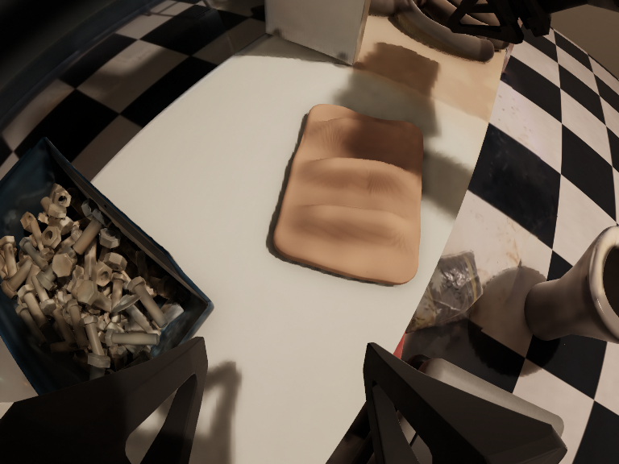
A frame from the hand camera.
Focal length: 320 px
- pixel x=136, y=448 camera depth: 15.6 centimetres.
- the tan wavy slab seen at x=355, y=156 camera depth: 24.9 centimetres.
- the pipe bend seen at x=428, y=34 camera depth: 34.2 centimetres.
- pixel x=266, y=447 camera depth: 16.7 centimetres.
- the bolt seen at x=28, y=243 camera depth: 15.8 centimetres.
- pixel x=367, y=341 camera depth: 20.0 centimetres.
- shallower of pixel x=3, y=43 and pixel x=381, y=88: Pixel x=381, y=88.
